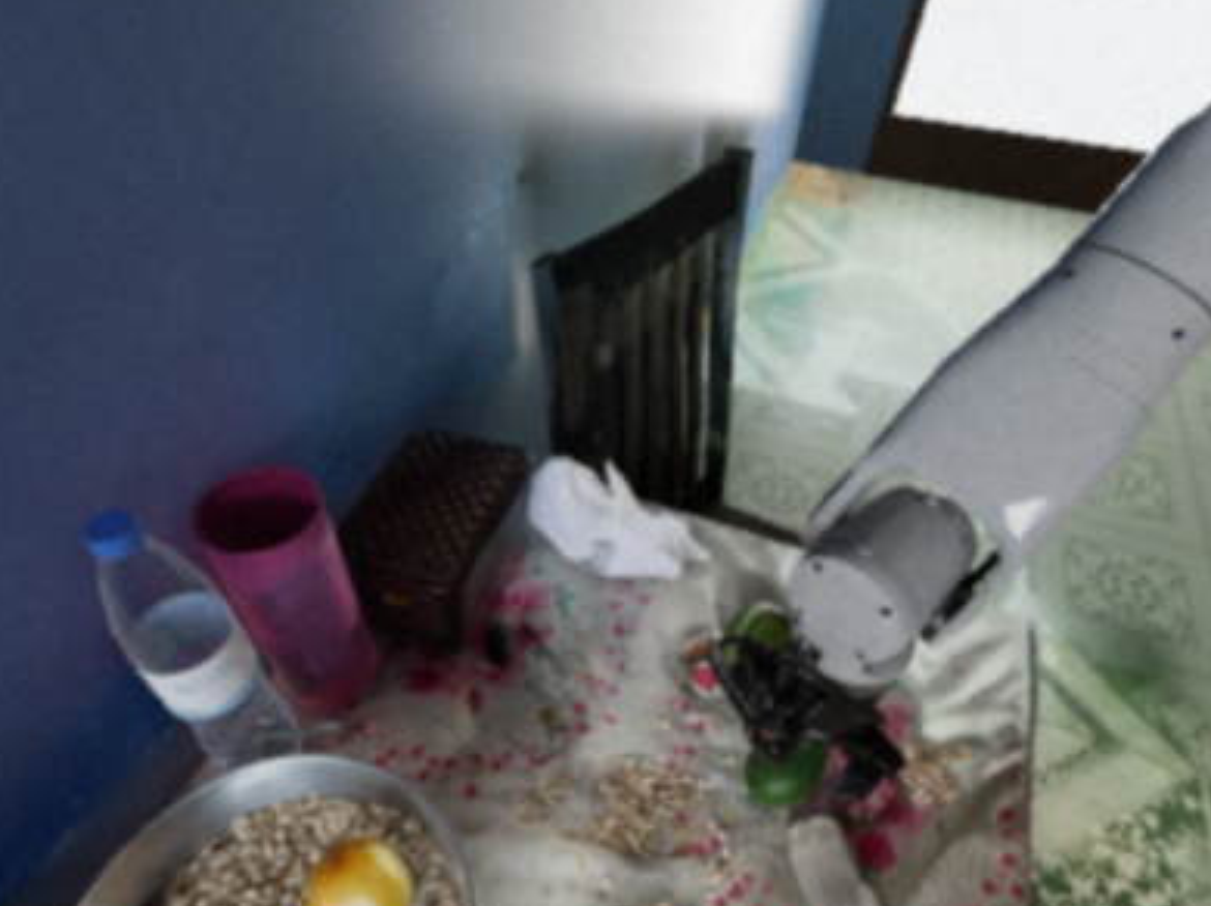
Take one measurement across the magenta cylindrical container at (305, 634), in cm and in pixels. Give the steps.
Actual size ≈ 9.6 cm
Opposite edges: (242, 616), (341, 558)
Apparent size = √((341 - 242)² + (616 - 558)²) = 115 px
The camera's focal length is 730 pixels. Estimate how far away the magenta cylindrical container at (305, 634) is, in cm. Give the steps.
Depth = focal length · actual size / apparent size = 730 · 9.6 / 115 = 60.9 cm
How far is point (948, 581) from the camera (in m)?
0.426
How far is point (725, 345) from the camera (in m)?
1.236
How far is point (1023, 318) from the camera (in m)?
0.377
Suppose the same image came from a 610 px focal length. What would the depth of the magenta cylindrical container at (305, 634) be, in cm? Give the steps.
Depth = focal length · actual size / apparent size = 610 · 9.6 / 115 = 50.9 cm
